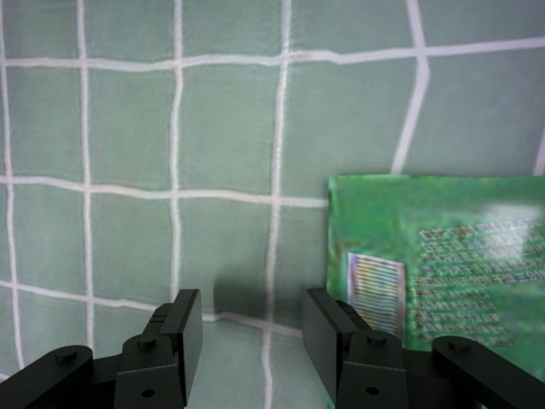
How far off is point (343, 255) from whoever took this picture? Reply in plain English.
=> Looks like 5.8in.
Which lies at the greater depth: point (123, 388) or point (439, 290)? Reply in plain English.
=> Point (439, 290) is more distant.
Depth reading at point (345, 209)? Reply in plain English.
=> It's about 5.7in away.
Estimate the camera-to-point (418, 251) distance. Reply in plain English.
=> It's roughly 5.5in from the lens.
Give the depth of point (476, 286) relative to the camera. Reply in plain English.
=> Estimated at 5.4in.
